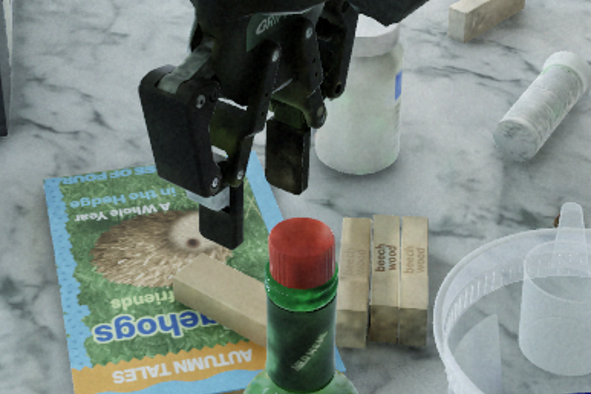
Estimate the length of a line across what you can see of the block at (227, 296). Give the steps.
True size ≈ 2.9 cm
Edge pixels: (215, 320), (241, 271)
Size in pixels = √((241 - 215)² + (320 - 271)²) = 55 px
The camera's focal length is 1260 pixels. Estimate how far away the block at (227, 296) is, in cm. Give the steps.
Distance from the camera = focal length · true size / size in pixels = 1260 · 2.9 / 55 = 66.4 cm
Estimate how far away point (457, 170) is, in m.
0.77
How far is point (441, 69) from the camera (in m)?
0.87
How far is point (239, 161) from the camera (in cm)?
55.5
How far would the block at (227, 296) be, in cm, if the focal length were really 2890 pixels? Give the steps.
Distance from the camera = focal length · true size / size in pixels = 2890 · 2.9 / 55 = 152.4 cm
